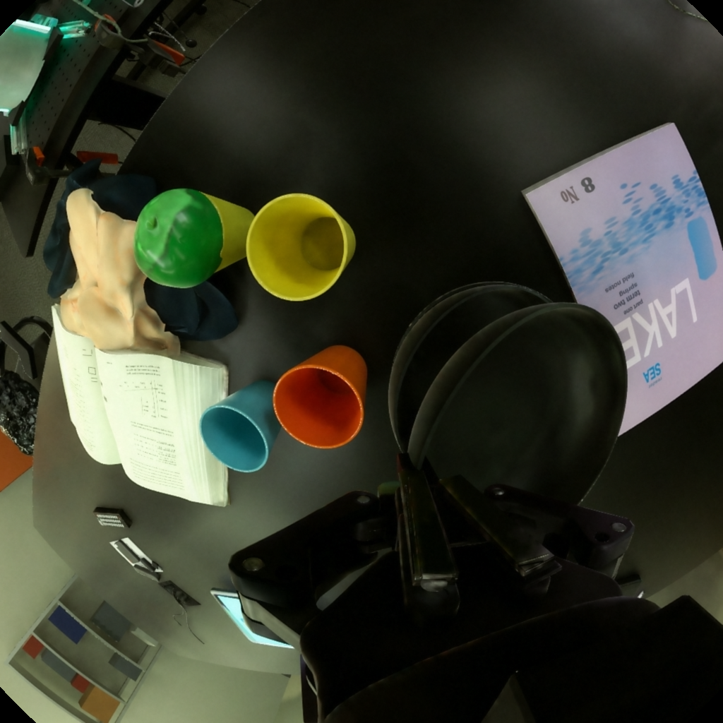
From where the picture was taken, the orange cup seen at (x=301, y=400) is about 31.3 centimeters away.
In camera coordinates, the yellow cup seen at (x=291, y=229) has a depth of 27.4 centimeters.
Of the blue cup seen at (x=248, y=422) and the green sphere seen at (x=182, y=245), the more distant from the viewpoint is the blue cup.
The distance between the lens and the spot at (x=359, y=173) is 27.0 centimeters.
